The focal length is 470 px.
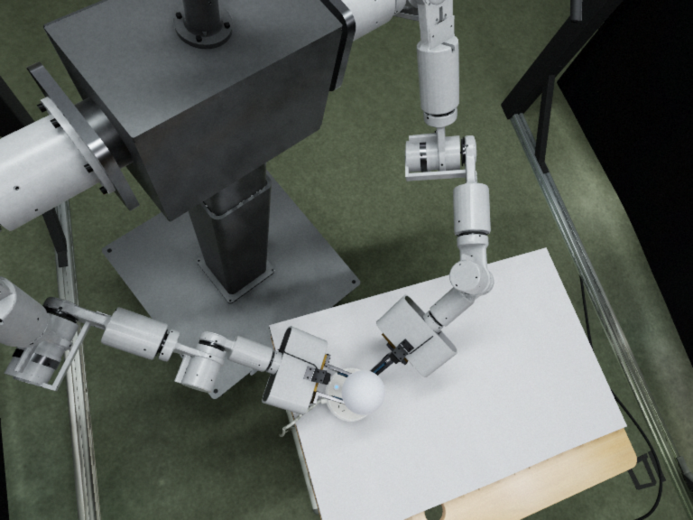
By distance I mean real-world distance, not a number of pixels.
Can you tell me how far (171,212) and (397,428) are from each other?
717 millimetres

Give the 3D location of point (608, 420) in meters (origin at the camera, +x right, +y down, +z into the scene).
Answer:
(0.669, 0.409, 1.190)

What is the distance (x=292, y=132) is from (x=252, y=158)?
8.1 cm

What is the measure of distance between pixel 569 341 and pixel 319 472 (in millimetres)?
731

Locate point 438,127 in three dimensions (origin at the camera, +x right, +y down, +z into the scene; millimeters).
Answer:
(178, -256, 904)

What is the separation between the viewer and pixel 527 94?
2.041 metres

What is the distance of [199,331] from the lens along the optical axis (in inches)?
54.17

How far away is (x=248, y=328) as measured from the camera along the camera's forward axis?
140.5 cm

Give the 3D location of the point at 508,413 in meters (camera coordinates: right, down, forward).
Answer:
(0.399, 0.377, 1.149)

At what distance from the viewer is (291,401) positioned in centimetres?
93.7

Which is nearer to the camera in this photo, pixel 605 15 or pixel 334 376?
pixel 334 376

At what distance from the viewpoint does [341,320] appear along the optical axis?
3.763ft

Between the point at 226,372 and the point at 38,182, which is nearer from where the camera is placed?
the point at 38,182

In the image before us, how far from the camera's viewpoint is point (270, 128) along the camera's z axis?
2.272ft

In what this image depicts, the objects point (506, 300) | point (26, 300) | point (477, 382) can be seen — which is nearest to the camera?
point (26, 300)

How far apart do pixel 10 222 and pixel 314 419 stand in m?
0.734

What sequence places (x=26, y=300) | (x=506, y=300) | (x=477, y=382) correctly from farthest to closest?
(x=506, y=300) > (x=477, y=382) > (x=26, y=300)

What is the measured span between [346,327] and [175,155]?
669mm

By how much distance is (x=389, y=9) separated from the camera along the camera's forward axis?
0.736m

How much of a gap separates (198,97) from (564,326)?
110.4 cm

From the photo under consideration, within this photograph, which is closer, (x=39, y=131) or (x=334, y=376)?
(x=39, y=131)

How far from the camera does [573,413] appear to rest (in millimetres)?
1179

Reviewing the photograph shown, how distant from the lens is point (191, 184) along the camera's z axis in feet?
2.191
